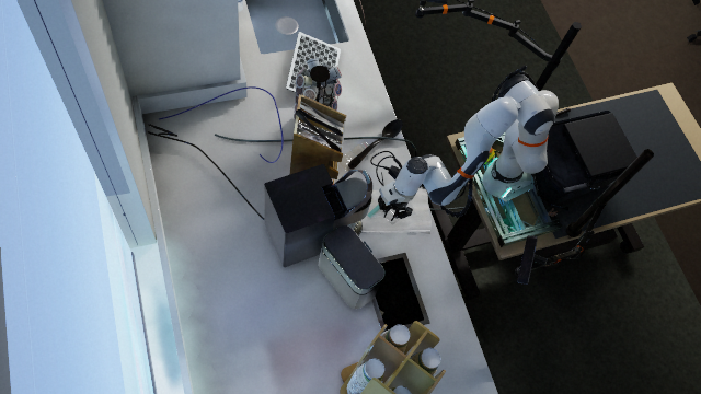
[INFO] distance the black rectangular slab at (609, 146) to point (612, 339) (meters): 1.2
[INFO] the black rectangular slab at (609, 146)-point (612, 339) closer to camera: black rectangular slab at (609, 146)
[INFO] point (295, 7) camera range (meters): 3.2
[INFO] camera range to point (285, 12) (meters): 3.2
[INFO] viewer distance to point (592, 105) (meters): 3.1
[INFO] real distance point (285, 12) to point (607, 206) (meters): 1.7
